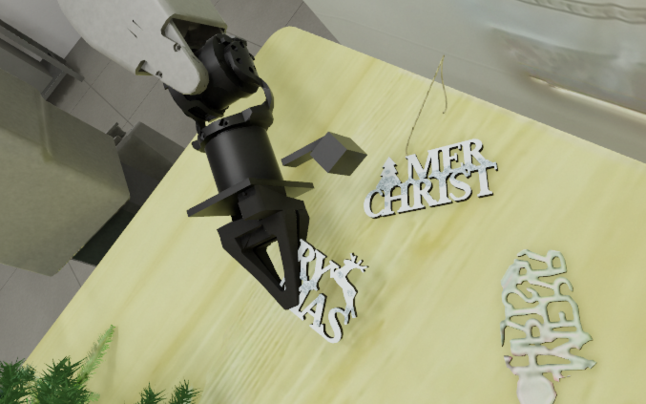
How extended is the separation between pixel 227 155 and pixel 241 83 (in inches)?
2.80

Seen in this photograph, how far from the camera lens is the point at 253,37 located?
205.7cm

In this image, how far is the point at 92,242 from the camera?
71.8 centimetres

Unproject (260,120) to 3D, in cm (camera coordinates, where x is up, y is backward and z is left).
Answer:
(7.1, -42.6, 5.4)

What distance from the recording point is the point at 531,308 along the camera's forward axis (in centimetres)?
34.2

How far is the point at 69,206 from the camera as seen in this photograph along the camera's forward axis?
0.644m

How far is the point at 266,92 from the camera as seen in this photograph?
43.9cm

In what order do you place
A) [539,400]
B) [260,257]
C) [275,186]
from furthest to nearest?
[260,257] > [275,186] > [539,400]

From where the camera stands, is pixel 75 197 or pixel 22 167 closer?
pixel 22 167

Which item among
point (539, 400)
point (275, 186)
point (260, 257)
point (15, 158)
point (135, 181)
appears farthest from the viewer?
point (135, 181)

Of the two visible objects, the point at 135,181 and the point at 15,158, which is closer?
the point at 15,158

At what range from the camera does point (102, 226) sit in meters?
0.693

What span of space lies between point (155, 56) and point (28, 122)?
0.895 feet

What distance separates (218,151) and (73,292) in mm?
1895

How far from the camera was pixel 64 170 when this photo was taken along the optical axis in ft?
2.002

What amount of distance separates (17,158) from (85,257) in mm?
203

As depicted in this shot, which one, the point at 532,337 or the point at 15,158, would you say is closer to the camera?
the point at 532,337

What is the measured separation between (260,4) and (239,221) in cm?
195.6

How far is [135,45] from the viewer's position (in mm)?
423

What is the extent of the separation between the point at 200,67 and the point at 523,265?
0.999 ft

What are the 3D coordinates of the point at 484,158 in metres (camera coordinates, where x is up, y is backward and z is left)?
(0.037, -0.404, -0.137)

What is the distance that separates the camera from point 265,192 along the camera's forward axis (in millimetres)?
389

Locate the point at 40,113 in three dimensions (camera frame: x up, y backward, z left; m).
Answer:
(0.114, -0.637, 0.358)
